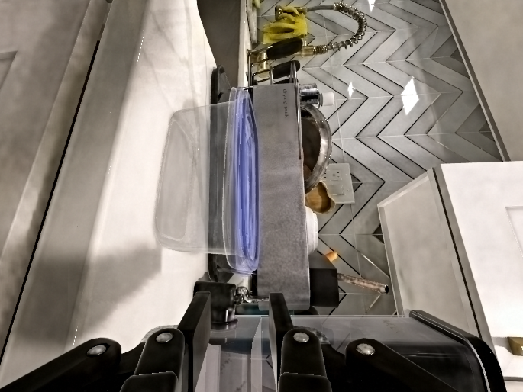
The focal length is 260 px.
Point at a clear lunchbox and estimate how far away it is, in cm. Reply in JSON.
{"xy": [208, 137], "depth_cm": 21.2}
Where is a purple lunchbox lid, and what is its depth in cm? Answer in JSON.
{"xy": [244, 268], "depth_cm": 18.7}
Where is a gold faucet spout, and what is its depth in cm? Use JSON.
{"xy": [319, 51], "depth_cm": 85.2}
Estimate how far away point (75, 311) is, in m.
0.13
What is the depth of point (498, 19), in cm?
75.2
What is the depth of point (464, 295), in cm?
39.1
